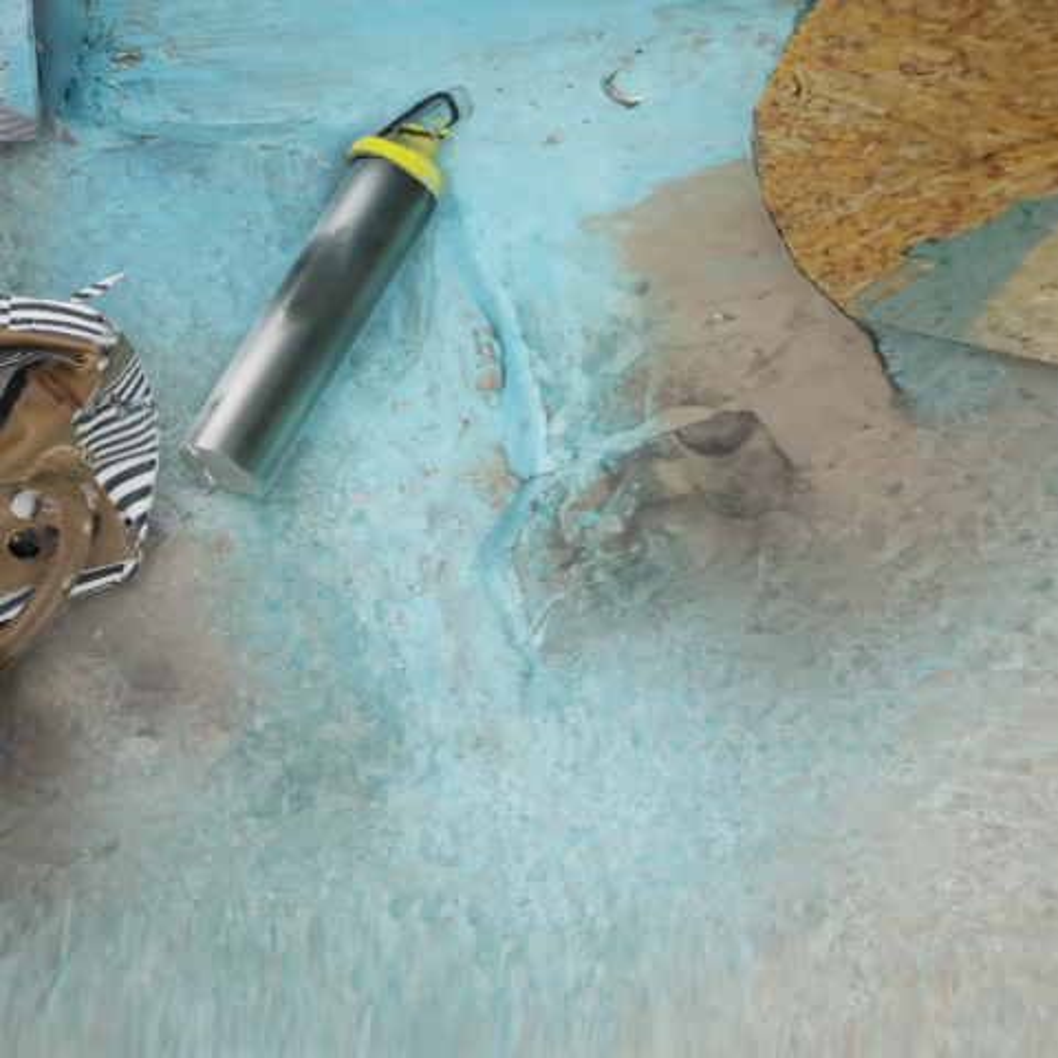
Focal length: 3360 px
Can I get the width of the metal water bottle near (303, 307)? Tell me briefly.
0.07 m or so.
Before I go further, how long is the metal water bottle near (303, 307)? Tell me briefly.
0.27 m end to end.
